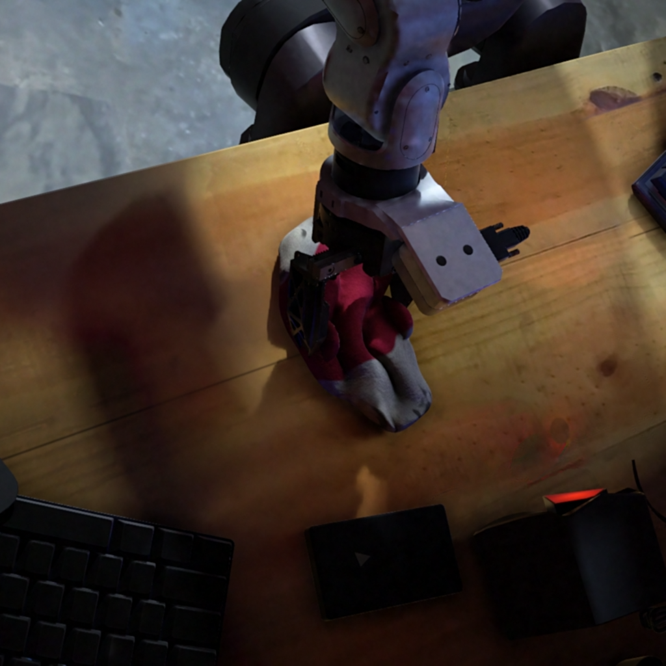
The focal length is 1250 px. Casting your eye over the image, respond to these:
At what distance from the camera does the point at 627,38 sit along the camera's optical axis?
2103mm

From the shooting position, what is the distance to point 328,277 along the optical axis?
0.719 metres

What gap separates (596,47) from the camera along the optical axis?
2064mm

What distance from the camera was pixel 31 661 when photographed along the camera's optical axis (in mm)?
637

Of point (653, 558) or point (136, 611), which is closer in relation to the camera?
point (136, 611)

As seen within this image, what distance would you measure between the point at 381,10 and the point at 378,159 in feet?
0.285

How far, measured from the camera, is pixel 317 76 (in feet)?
3.022

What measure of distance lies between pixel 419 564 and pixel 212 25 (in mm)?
1151

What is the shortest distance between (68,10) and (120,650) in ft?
3.863

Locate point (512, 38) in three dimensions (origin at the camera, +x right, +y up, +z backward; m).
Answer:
(0.150, 0.247, -1.045)

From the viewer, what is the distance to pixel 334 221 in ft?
2.338

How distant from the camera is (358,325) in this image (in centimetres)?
77.7

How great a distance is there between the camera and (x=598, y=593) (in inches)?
27.93

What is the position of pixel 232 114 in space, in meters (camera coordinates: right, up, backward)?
(-0.138, 0.299, -1.712)

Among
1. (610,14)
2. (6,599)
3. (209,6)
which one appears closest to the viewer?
(6,599)

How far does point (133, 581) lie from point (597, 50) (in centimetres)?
160.4

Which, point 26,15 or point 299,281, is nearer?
point 299,281
